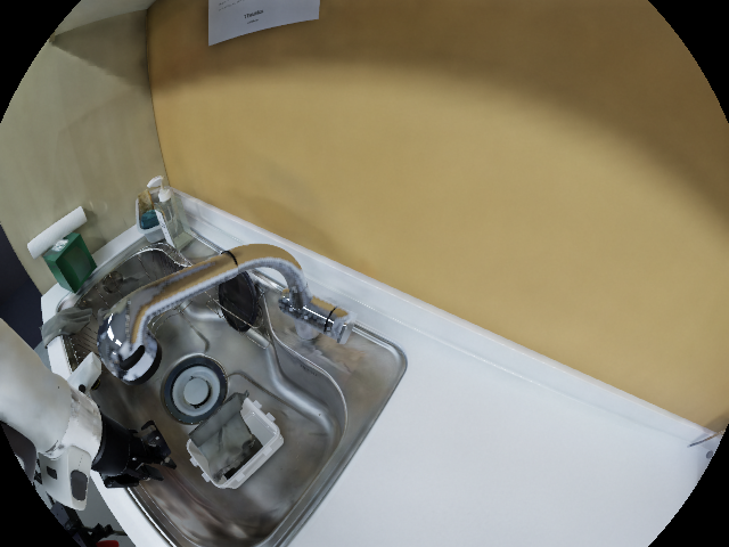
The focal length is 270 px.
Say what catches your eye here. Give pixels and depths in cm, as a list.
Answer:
- silver faucet lever handle (340, 319): 38.3 cm
- green tissue box (79, 268): 45.5 cm
- sink drain cover (197, 391): 55.0 cm
- white paper towel roll (66, 222): 42.2 cm

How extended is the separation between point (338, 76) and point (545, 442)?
2.110ft

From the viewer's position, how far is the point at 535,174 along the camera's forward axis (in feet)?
0.838

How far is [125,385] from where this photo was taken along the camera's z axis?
0.480m

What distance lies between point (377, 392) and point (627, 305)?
0.409 meters

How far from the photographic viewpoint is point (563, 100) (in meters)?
0.190

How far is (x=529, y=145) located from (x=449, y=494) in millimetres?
453

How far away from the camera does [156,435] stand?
0.737ft

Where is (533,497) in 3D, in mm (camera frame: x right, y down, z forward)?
(255, 337, 252)

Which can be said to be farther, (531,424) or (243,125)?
(243,125)

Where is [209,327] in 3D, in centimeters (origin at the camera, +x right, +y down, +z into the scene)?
(-44.0, 15.3, 67.1)

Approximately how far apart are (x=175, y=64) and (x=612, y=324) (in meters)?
1.048

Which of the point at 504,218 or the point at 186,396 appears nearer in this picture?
the point at 504,218

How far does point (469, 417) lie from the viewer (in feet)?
1.192

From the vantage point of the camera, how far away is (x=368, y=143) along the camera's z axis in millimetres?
345

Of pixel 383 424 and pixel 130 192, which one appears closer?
pixel 383 424

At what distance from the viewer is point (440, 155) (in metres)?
0.306

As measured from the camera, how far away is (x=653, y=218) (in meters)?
0.185
